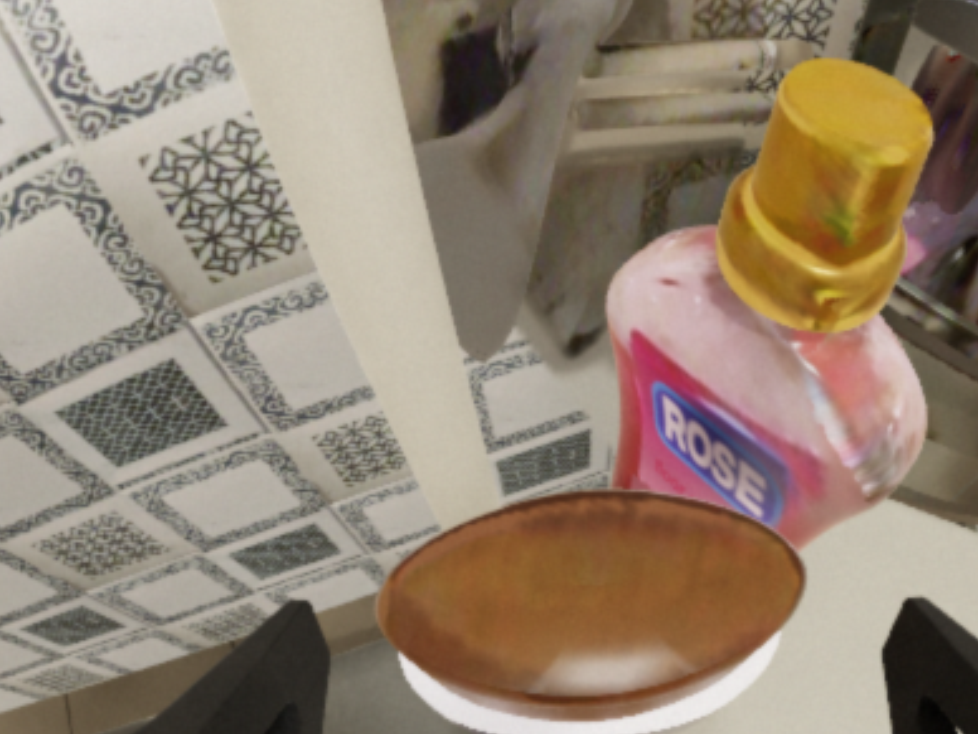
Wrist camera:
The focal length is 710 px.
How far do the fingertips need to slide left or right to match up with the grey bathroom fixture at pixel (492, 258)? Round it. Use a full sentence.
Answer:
The lateral move that lines the hand up with the grey bathroom fixture at pixel (492, 258) is 6 cm left.
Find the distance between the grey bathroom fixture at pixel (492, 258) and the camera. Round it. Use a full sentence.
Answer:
The estimated depth of the grey bathroom fixture at pixel (492, 258) from the camera is 41 cm.
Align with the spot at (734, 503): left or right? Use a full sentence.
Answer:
In the photo, the spot at (734, 503) is found to the right of the gripper.
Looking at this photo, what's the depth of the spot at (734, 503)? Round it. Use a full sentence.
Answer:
The scene depth at the spot at (734, 503) is 22 cm.
